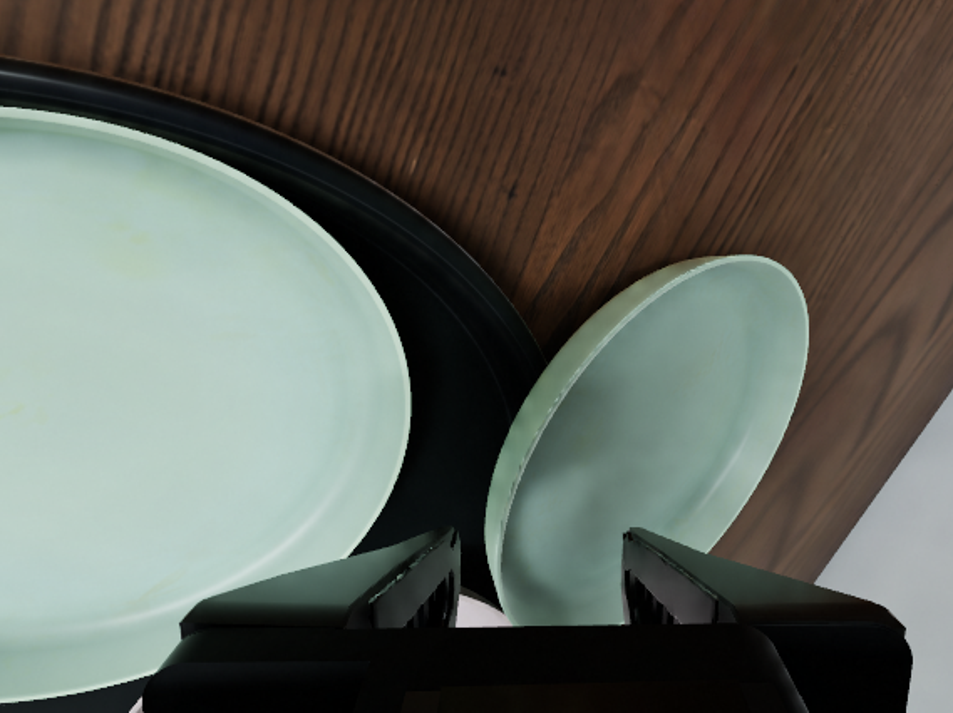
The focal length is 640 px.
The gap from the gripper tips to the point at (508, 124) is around five inches.
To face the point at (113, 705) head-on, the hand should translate six inches left and four inches down.
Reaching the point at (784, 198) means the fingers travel four inches right, three inches up and six inches forward.
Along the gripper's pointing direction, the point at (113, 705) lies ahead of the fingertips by three inches.
